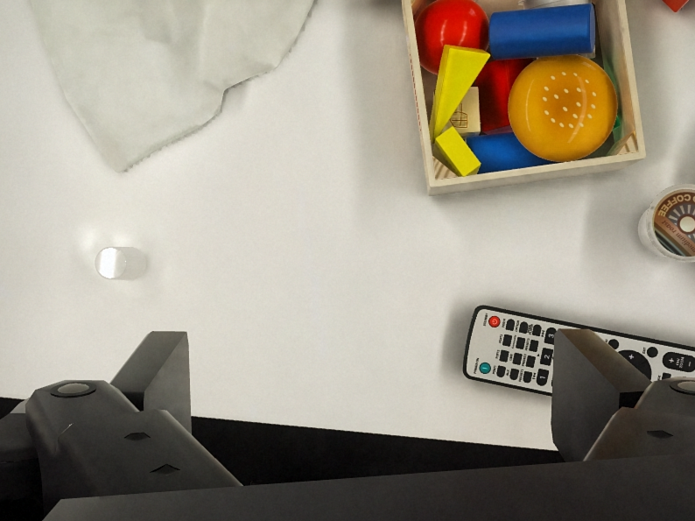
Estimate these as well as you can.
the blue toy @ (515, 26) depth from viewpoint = 53 centimeters
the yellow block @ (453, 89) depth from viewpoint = 53 centimeters
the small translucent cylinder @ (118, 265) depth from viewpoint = 58 centimeters
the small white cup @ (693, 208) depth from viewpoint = 54 centimeters
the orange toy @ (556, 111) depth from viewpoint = 54 centimeters
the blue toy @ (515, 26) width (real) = 3 centimeters
